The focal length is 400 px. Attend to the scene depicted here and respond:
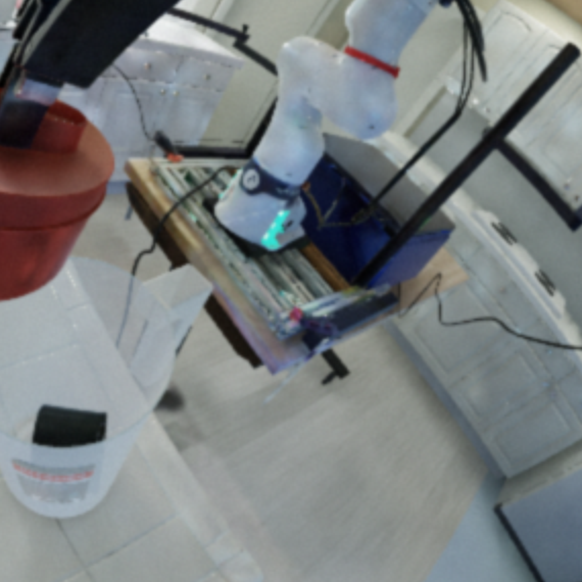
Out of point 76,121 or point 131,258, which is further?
point 131,258

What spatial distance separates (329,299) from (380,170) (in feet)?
1.523

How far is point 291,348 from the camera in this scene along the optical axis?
0.729 metres

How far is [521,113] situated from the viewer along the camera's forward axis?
24.77 inches

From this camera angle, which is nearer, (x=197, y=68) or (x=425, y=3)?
(x=425, y=3)

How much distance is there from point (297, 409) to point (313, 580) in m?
0.751

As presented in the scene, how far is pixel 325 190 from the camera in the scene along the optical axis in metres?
0.960

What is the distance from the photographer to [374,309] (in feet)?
2.967

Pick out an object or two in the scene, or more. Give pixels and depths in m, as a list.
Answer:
- translucent plastic jug (127,348): 0.286 m

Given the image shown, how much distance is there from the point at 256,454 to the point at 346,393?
2.179 feet

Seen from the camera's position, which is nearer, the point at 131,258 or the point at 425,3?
the point at 425,3

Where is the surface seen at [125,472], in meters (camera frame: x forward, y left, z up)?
(0.345, 0.164, -0.175)

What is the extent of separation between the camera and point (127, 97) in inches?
64.95

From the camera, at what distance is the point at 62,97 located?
1.413m

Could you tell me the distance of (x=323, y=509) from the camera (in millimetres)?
1436

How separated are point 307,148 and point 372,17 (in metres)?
0.255

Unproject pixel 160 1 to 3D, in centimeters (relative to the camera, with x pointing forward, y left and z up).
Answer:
(9.3, 3.5, 8.6)

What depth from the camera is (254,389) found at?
66.34 inches
